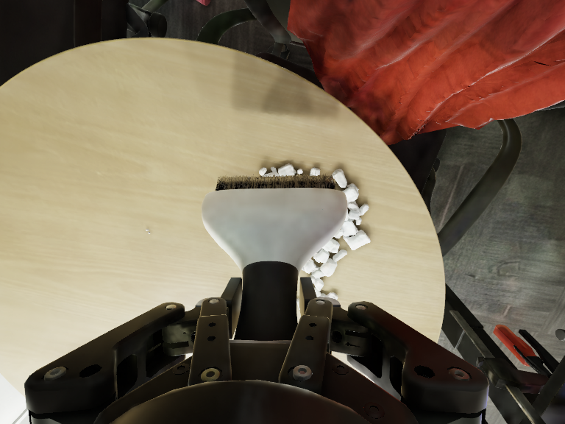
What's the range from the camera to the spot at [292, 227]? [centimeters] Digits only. 21
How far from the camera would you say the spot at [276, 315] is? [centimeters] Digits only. 14
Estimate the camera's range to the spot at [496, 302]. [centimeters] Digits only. 129
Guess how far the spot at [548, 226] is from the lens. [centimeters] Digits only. 115
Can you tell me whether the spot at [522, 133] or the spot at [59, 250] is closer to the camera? spot at [59, 250]
